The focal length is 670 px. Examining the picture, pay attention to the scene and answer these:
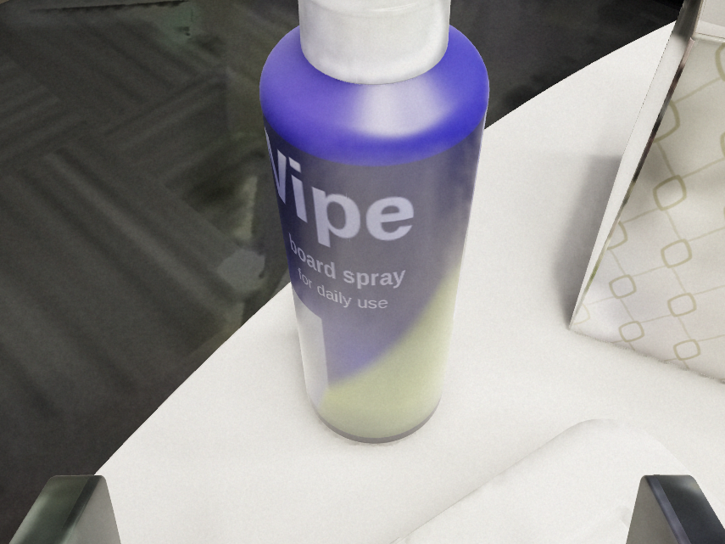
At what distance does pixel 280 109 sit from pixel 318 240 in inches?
1.29

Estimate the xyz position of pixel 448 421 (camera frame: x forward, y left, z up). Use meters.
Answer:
(0.241, -0.031, -0.054)

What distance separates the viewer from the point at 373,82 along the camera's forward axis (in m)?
0.13

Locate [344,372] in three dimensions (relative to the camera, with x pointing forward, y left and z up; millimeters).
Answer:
(199, 5, -30)

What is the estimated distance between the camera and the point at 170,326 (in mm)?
1144

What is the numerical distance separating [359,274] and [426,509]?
0.332 feet

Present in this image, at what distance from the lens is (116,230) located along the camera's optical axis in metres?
1.28

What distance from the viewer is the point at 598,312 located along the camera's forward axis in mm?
249

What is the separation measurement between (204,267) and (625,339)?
1.04 metres

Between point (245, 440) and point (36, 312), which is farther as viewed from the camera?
point (36, 312)

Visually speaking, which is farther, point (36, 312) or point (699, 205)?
point (36, 312)

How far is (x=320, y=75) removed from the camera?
13.4 cm

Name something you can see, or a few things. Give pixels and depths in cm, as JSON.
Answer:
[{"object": "spray bottle", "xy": [348, 179], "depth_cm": 13.7}]

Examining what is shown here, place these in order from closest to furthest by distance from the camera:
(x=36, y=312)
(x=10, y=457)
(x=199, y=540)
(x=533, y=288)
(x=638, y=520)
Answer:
(x=638, y=520), (x=199, y=540), (x=533, y=288), (x=10, y=457), (x=36, y=312)

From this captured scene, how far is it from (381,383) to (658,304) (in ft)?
0.34

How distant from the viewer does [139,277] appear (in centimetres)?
121.1

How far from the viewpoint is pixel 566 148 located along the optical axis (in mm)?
333

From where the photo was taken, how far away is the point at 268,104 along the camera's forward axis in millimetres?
140
